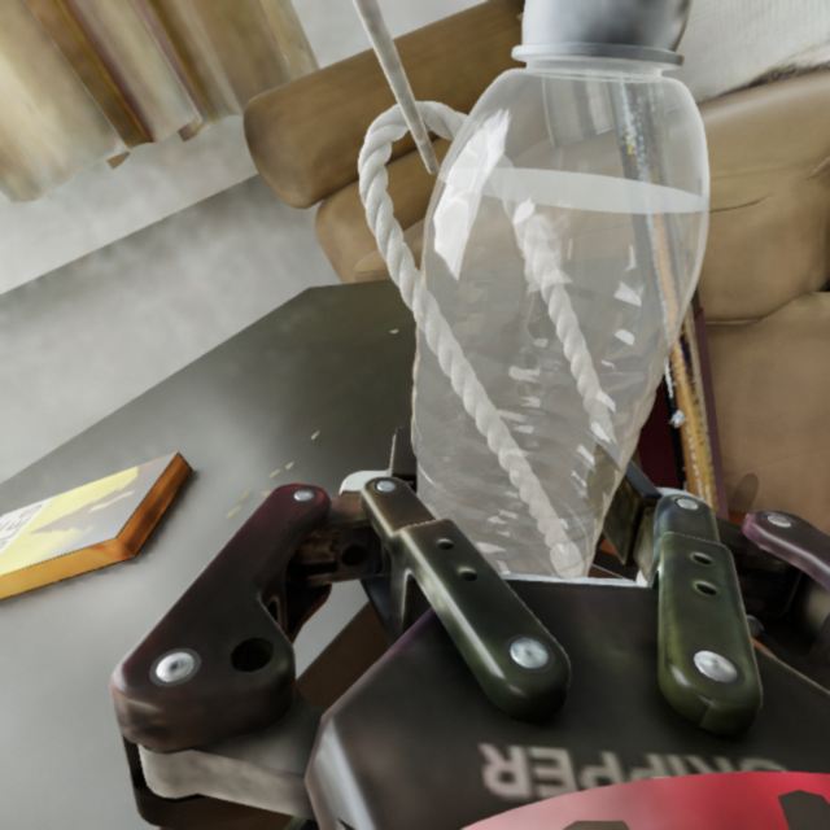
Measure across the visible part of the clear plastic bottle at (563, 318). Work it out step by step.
Real span ~ 5.6 cm
Edge pixels: (417, 303), (680, 330)
Span in the image = sqrt((680 - 417)**2 + (330 - 303)**2) = 264 px
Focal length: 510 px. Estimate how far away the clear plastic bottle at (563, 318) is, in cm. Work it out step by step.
Depth = focal length * real span / span in the image = 510 * 5.6 / 264 = 10.8 cm
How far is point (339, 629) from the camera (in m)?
0.208
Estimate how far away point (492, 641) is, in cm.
7.2
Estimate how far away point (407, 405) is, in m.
0.343
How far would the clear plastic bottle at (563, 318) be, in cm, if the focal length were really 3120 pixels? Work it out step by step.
Depth = focal length * real span / span in the image = 3120 * 5.6 / 264 = 66.2 cm
